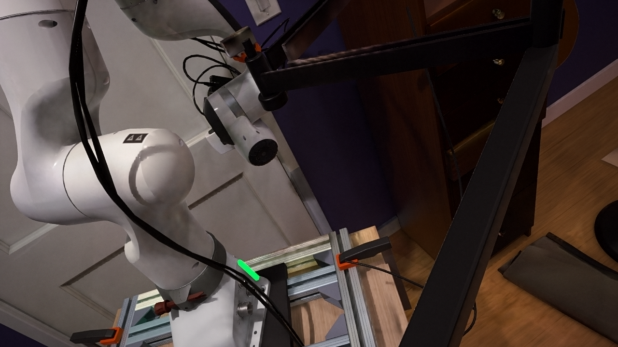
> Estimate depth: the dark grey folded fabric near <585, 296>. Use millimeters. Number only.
1271
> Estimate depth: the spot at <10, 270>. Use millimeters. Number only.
1051
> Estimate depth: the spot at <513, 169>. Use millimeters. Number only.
239
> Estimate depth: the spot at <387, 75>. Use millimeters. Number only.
1014
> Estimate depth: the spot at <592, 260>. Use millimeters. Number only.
1332
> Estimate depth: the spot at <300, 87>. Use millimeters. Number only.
409
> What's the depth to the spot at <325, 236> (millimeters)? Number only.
732
